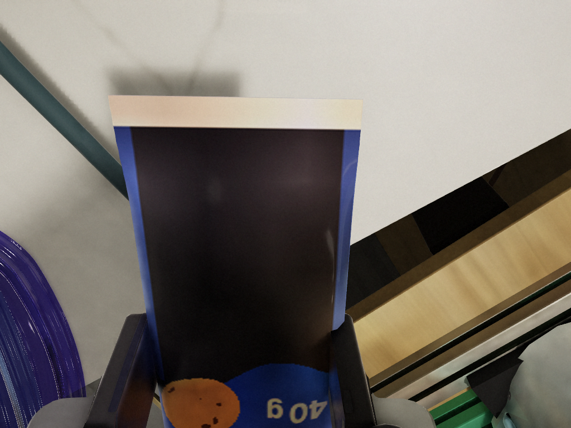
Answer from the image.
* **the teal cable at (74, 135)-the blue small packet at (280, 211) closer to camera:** blue small packet
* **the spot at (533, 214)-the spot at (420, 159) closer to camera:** spot at (420, 159)
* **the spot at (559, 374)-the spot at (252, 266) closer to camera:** spot at (252, 266)
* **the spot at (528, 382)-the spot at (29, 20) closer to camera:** spot at (29, 20)
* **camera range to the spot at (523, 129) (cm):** 22.9
